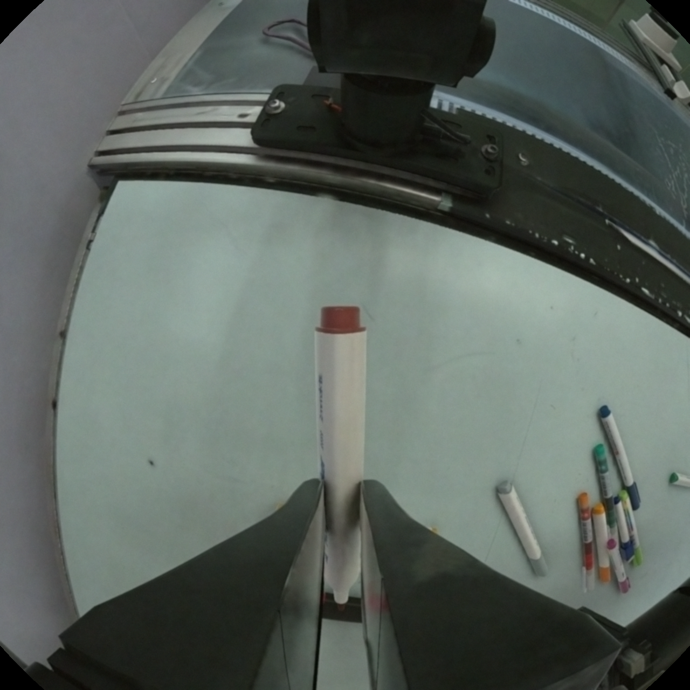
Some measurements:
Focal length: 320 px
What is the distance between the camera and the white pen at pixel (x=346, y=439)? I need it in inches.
3.0 inches
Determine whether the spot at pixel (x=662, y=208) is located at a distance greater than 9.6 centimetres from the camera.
yes
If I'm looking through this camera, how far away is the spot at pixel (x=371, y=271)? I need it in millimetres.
222 millimetres
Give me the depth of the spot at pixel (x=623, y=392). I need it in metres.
0.213 metres
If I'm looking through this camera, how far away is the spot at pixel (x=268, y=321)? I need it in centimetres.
22.0 centimetres
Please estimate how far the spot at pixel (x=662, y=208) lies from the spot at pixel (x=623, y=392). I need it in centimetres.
24.9 centimetres
